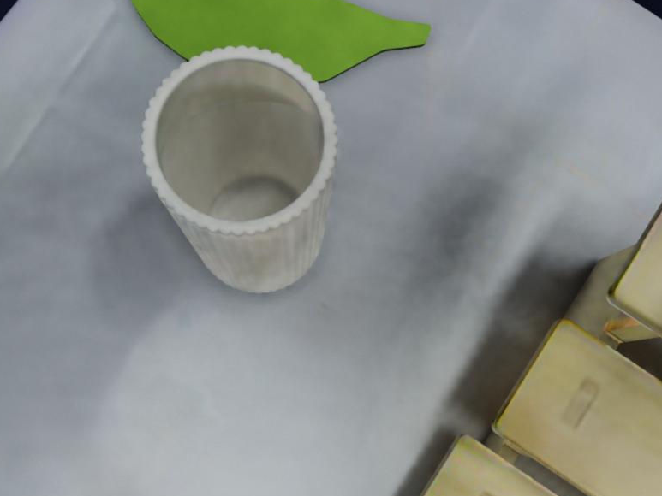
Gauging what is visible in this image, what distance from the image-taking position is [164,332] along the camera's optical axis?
0.52 meters

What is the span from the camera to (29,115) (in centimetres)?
53.4

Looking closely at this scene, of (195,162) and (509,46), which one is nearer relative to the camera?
(195,162)

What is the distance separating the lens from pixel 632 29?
0.56 meters

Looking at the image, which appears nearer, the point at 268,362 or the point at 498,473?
the point at 498,473

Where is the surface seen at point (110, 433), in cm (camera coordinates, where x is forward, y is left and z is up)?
(50.7, 13.0, -10.9)

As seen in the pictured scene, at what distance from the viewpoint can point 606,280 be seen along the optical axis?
48.4cm

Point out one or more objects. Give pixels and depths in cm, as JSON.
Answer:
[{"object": "white cylindrical vase", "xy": [248, 186], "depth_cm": 52.6}]

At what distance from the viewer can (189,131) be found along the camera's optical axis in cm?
38.6

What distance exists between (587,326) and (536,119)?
153mm

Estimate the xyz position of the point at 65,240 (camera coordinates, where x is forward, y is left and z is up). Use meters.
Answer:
(0.523, 0.161, 0.004)

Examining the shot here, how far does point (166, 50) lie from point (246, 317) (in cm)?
17.8

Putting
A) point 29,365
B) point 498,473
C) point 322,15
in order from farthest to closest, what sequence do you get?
point 322,15 > point 29,365 > point 498,473

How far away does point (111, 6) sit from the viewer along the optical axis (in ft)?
1.80

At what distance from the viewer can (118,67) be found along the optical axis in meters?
0.54

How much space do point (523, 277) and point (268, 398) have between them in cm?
17.4

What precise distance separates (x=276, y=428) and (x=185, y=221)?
0.704ft

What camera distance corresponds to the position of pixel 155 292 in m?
0.52
